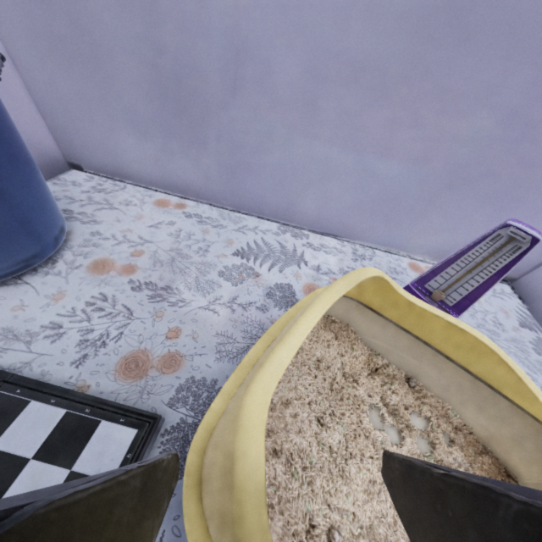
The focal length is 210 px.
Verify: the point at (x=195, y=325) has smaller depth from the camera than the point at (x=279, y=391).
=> no
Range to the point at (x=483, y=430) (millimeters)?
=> about 256 millimeters
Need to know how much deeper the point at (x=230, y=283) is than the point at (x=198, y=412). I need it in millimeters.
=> about 126 millimeters
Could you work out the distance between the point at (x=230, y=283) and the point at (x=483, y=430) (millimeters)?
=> about 393 millimeters
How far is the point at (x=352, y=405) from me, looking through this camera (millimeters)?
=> about 262 millimeters
